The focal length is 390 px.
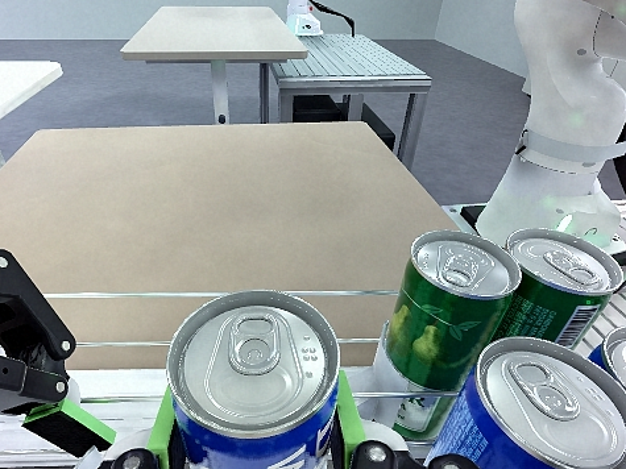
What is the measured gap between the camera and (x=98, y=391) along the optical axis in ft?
0.872

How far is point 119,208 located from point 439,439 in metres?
0.435

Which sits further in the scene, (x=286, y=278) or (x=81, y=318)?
(x=286, y=278)

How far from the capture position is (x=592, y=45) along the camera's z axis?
0.507 meters

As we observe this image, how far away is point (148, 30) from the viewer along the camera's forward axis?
1.467m

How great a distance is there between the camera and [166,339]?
12.58 inches

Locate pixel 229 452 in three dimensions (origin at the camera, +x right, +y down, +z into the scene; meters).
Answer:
(-0.022, 0.057, 0.100)

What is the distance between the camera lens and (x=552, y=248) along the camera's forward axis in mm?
223

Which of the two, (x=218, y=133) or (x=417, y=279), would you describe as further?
(x=218, y=133)

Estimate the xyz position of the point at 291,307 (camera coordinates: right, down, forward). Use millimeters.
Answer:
(-8, 25, 136)

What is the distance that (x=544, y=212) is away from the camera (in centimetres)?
60.2

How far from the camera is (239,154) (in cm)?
61.8

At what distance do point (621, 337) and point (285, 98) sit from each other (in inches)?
59.67

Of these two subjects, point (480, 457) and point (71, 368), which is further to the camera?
point (71, 368)

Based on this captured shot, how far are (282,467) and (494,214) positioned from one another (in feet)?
2.084

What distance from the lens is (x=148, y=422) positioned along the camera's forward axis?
252 mm

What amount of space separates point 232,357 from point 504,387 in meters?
0.098
